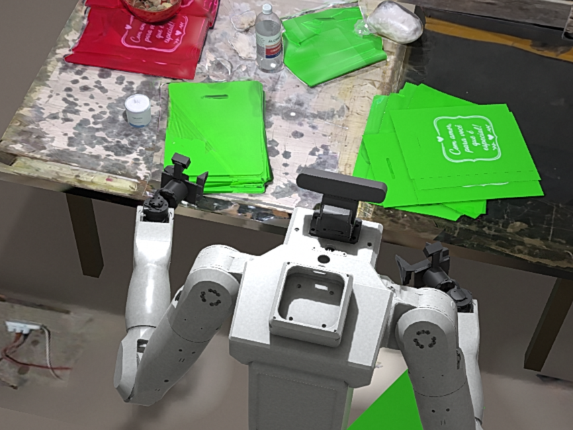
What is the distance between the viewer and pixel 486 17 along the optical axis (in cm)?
356.3

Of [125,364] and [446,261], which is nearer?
[125,364]

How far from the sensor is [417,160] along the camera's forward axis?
3092 mm

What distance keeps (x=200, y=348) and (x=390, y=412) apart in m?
1.454

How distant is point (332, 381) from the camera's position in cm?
179.5

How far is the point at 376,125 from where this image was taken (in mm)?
3187

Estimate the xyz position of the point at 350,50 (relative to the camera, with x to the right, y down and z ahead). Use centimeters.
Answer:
(21.4, -55.3, 337.1)

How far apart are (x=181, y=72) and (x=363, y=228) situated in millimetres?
1481

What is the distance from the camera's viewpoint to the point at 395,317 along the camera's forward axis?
1.987 meters

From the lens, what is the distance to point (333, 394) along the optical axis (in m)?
1.824

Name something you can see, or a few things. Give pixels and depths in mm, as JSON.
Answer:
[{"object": "clear bottle", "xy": [269, 29], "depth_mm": 3191}, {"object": "green bag", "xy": [336, 54], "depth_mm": 3361}]

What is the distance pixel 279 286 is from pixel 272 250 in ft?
0.399

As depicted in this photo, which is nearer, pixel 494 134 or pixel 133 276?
pixel 133 276

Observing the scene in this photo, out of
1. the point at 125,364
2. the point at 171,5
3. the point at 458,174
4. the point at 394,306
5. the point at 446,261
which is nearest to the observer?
the point at 394,306

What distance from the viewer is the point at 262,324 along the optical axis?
1.782m

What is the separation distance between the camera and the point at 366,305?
5.899ft

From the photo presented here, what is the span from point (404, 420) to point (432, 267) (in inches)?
41.79

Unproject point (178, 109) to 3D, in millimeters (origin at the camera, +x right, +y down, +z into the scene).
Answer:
(-339, -332, 3162)
